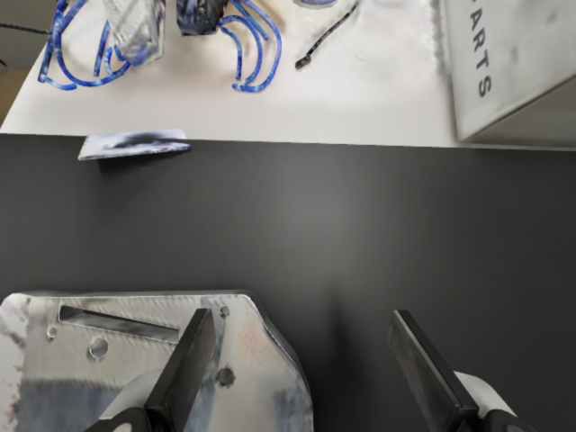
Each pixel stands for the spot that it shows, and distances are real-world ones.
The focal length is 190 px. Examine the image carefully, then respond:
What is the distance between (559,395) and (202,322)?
0.290 meters

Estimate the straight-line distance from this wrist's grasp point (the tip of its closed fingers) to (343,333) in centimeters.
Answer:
8.8

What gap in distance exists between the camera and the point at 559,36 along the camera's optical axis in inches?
5.33

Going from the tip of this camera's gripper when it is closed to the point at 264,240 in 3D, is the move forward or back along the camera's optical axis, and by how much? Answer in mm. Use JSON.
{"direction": "forward", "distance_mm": 71}

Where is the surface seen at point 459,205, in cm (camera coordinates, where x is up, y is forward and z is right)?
(1.0, 18.3, 16.2)

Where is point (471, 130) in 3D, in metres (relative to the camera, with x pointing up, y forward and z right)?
(0.089, 0.199, 0.189)

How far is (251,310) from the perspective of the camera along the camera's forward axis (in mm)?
151

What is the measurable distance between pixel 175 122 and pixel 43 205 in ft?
0.477

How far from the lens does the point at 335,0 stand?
0.788ft

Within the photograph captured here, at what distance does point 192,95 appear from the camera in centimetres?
22.5

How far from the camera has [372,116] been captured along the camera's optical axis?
0.221 metres

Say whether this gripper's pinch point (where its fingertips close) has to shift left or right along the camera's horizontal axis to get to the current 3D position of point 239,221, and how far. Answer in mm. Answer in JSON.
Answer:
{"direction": "left", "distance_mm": 52}

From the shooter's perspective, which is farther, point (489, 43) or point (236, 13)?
point (236, 13)

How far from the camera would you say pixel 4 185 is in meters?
0.185

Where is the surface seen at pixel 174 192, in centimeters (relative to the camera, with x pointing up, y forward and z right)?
(2.3, 18.5, -10.9)

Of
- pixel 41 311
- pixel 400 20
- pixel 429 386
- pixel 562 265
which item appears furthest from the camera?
pixel 400 20

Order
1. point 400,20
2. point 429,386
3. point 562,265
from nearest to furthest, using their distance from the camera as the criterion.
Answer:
point 429,386 → point 562,265 → point 400,20

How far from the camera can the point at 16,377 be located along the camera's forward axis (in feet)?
0.472

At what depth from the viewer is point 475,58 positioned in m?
0.198

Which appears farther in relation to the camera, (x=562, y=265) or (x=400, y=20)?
(x=400, y=20)

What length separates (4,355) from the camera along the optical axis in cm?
14.6

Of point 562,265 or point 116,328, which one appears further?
point 562,265

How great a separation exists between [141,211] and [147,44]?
19.0cm

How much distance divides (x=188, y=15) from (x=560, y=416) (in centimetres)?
52.3

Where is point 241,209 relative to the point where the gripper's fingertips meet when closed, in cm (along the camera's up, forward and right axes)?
(5.6, 7.5, -5.1)

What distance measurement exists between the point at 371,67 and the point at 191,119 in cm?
22.1

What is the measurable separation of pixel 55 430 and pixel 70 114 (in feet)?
0.964
